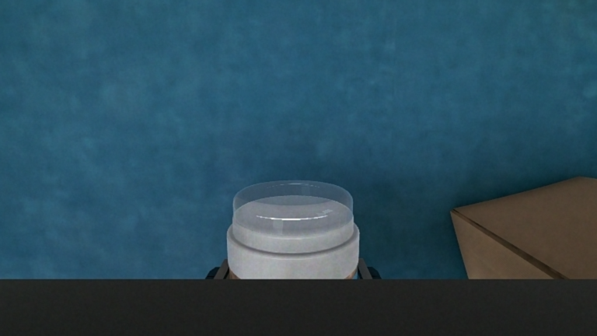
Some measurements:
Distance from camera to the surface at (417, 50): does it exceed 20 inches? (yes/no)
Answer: No.
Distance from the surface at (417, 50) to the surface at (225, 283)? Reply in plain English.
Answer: The real-world distance between the surface at (225, 283) and the surface at (417, 50) is approximately 27.8 centimeters.
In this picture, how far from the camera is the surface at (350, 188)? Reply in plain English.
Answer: The surface at (350, 188) is at a depth of 27.4 centimeters.
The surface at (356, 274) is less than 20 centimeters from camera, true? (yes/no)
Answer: Yes.
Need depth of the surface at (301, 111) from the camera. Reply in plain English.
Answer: The distance between the lens and the surface at (301, 111) is 26.2 centimeters.
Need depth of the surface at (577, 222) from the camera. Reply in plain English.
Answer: Looking through the camera, the surface at (577, 222) is about 19.8 centimeters away.
